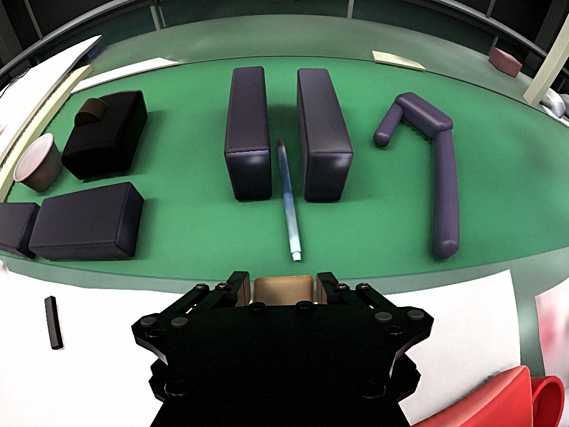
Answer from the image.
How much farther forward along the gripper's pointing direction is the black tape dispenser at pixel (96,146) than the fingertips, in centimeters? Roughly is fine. Approximately 7 centimeters.
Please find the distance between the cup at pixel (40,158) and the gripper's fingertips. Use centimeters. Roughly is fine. 35 centimeters away.
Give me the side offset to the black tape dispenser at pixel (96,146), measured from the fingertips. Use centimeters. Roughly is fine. Probably 19 centimeters left.
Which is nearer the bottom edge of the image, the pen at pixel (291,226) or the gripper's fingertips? The gripper's fingertips are nearer the bottom of the image than the pen at pixel (291,226).
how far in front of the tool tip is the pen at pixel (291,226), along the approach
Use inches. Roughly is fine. 3 inches ahead.
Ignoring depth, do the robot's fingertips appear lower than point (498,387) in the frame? No.
